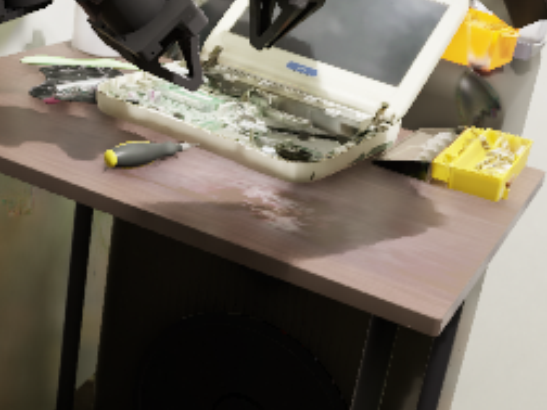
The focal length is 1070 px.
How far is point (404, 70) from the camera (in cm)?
115.8
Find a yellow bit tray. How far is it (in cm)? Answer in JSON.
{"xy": [452, 174], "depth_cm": 104.0}
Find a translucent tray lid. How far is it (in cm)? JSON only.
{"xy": [415, 152], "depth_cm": 112.8}
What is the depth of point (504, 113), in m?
1.223
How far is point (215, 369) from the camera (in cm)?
143.1
